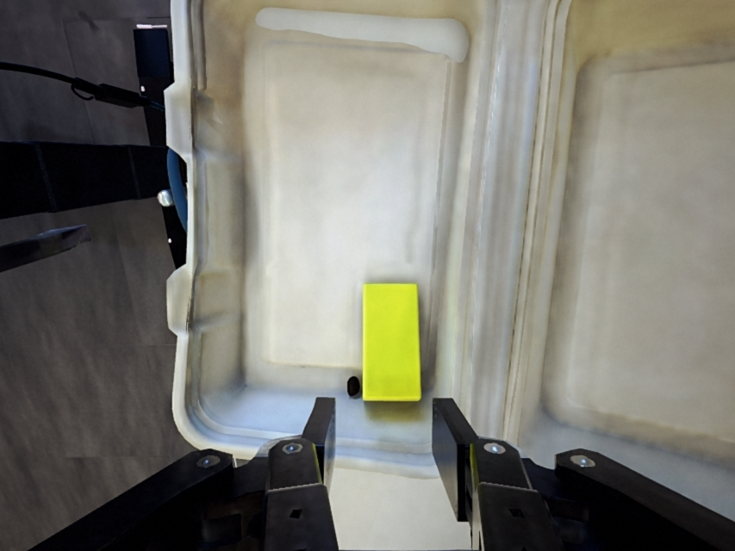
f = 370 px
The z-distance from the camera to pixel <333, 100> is eighteen centimetres.
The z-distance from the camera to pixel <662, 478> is sixteen centimetres.
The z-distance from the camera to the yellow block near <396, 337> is nineteen centimetres.
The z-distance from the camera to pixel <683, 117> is sixteen centimetres.
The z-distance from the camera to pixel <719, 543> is six centimetres.
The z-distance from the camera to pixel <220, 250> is eighteen centimetres.
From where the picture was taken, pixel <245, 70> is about eighteen centimetres away.
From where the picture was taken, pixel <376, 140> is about nineteen centimetres away.
